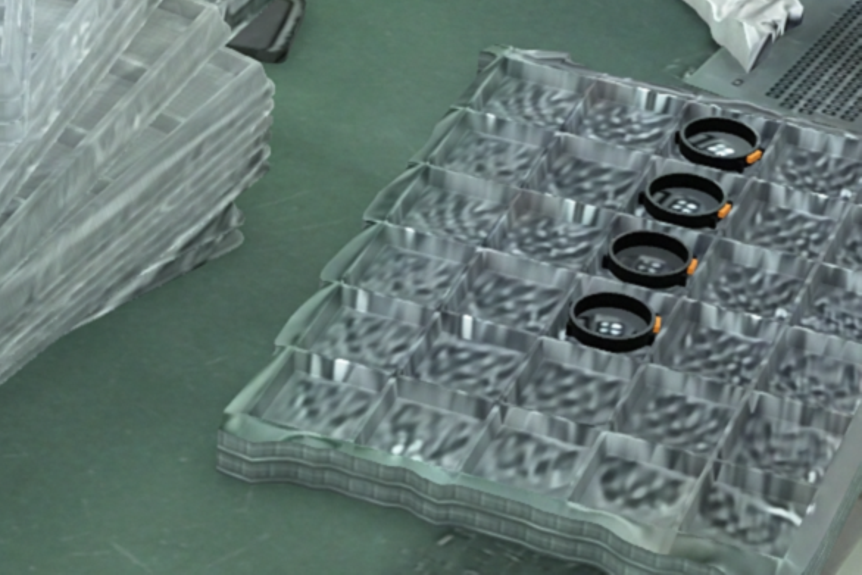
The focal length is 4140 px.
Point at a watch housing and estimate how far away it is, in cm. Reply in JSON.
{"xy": [699, 212], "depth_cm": 232.9}
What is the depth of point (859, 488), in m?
2.156
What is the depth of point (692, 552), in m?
2.062
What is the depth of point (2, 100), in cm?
207.9
